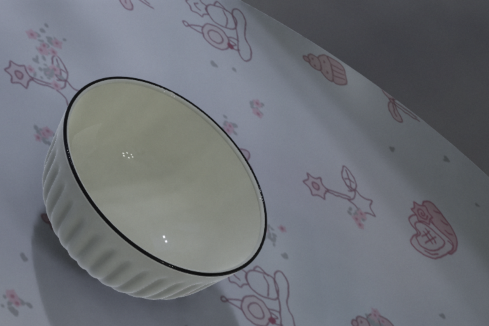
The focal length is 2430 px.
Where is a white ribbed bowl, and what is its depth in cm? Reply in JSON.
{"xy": [132, 161], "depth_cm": 125.9}
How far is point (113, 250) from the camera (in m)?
1.17
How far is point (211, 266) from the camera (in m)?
1.23
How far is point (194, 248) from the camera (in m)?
1.25
